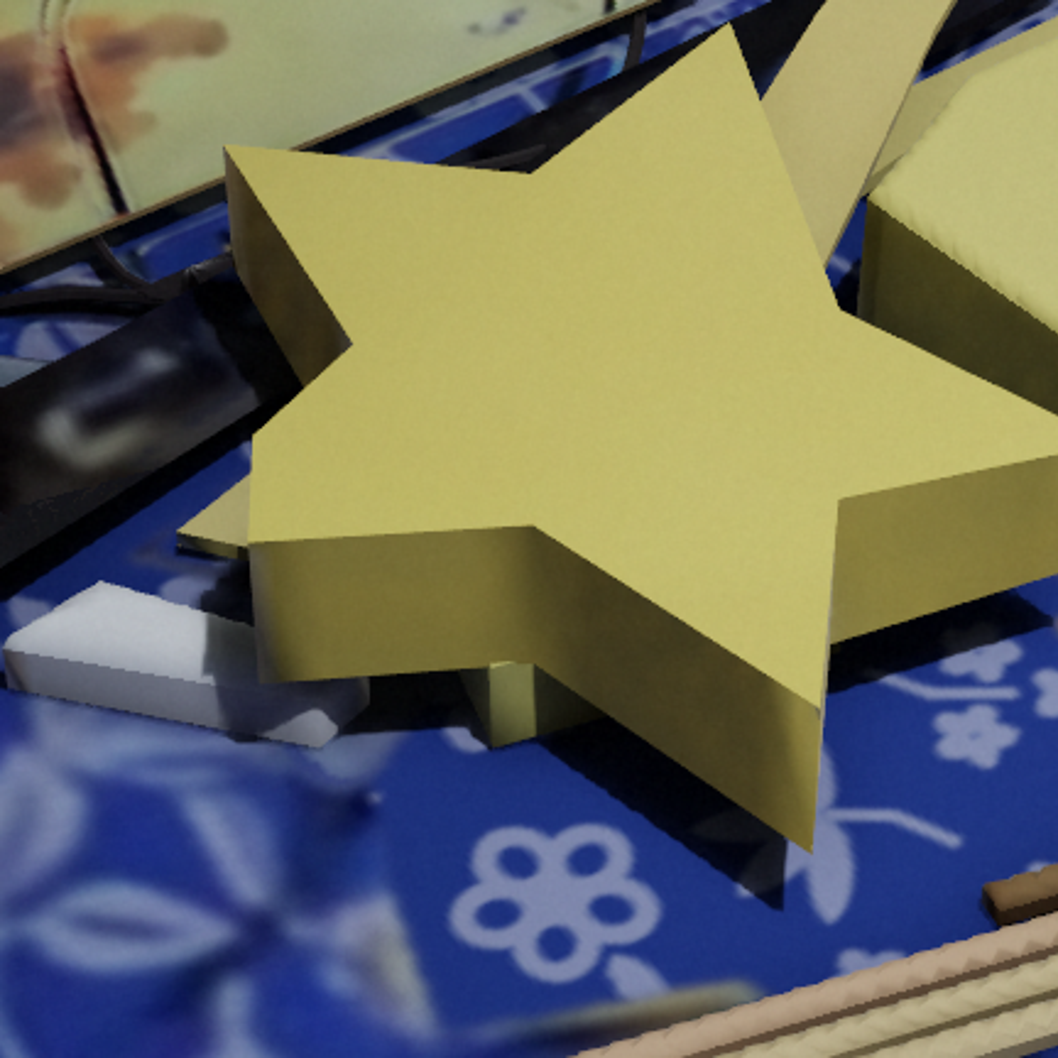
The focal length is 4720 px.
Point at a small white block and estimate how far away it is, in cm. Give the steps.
Pixel: (184, 664)
Opposite edges: (22, 628), (369, 695)
Size in pixels = √((369 - 22)² + (695 - 628)²) = 353 px
Actual size ≈ 3.3 cm
Distance = focal length × actual size / size in pixels = 4720 × 3.3 / 353 = 44.1 cm
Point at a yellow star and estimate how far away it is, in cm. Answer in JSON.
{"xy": [498, 432], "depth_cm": 43.7}
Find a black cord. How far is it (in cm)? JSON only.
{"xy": [143, 290], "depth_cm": 48.7}
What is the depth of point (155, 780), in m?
0.446
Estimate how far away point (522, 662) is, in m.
0.443
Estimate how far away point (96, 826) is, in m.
0.442
